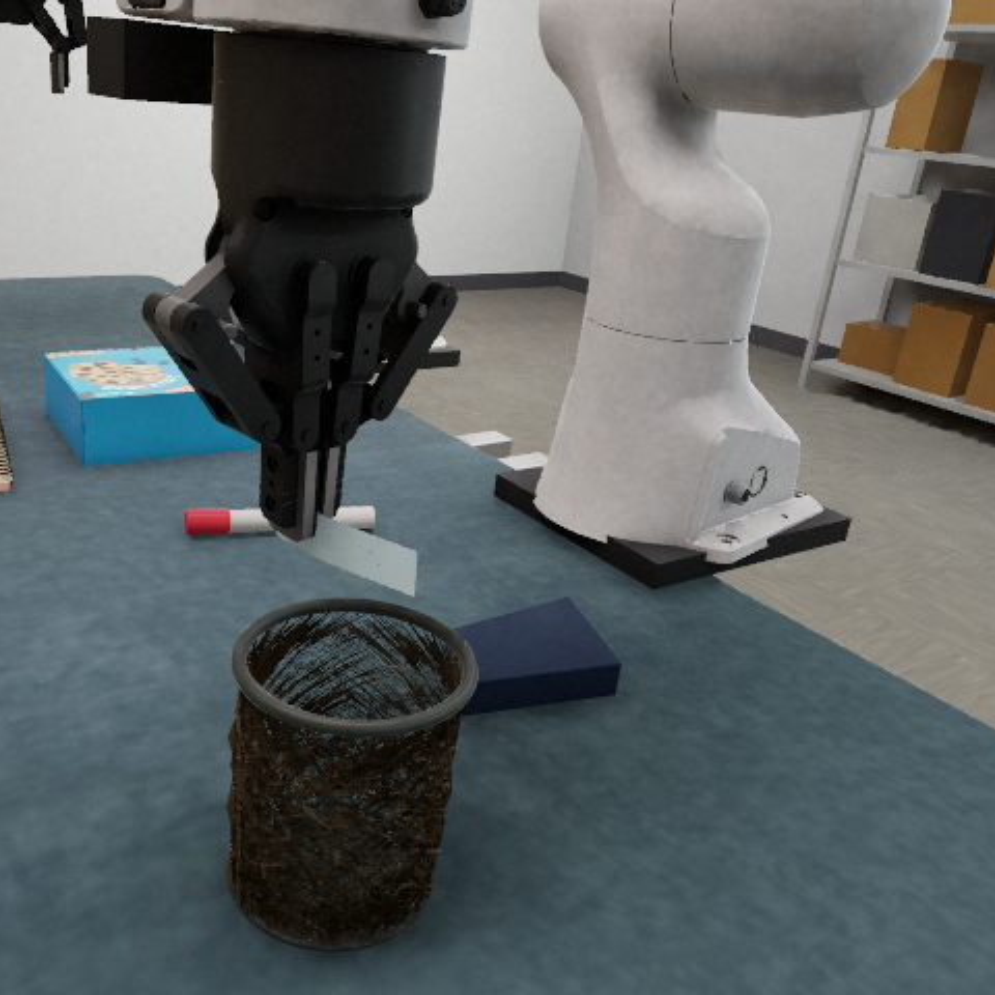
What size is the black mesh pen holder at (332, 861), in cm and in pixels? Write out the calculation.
Real span ≈ 13.0 cm
Edges: (346, 951), (356, 599)
Span in the image = √((356 − 346)² + (951 − 599)²) = 352 px
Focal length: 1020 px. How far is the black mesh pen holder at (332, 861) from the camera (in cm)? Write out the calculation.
Distance from the camera = focal length × real span ÷ span in the image = 1020 × 13.0 ÷ 352 = 37.7 cm
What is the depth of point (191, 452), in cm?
82.6
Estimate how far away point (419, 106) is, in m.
0.315
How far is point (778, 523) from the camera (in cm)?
73.0
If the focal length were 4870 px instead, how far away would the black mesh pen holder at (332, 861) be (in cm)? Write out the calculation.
Distance from the camera = focal length × real span ÷ span in the image = 4870 × 13.0 ÷ 352 = 179.9 cm
